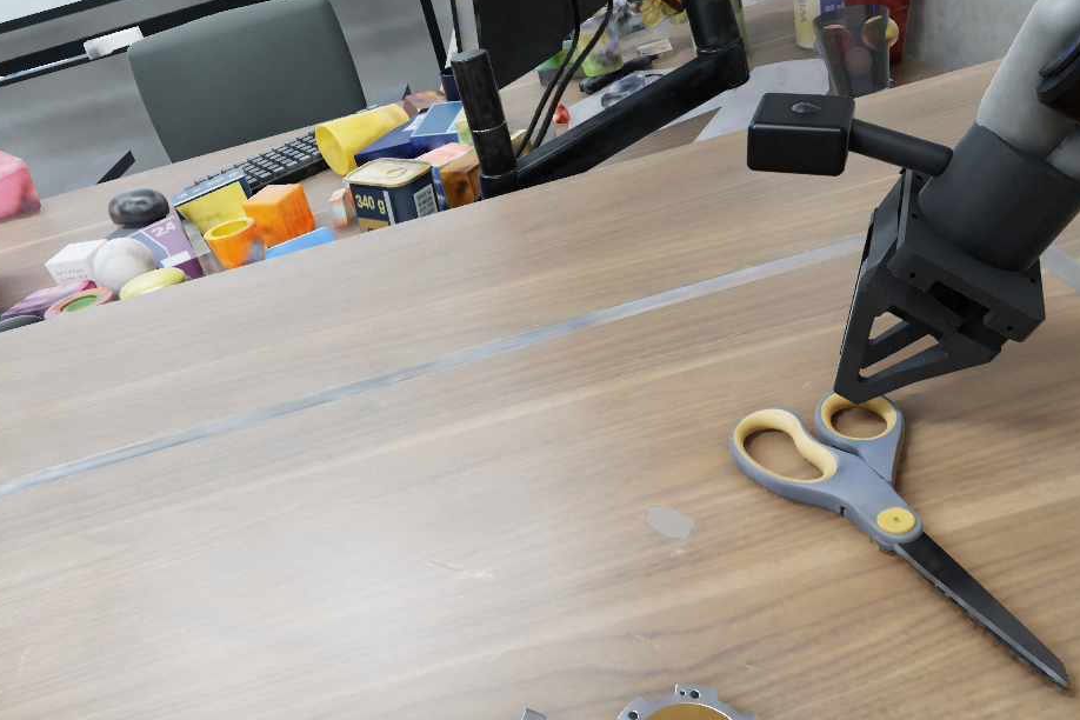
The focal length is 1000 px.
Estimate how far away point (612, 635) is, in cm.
42.5
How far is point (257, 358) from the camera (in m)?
0.723
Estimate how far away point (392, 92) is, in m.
1.913
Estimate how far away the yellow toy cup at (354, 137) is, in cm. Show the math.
Real size ≈ 12.7 cm
Endpoints: (322, 154), (406, 112)
Apparent size = √((406 − 322)² + (154 − 112)²) = 94 px
Distance = focal length × real size ÷ apparent size = 1000 × 12.7 ÷ 94 = 135.1 cm
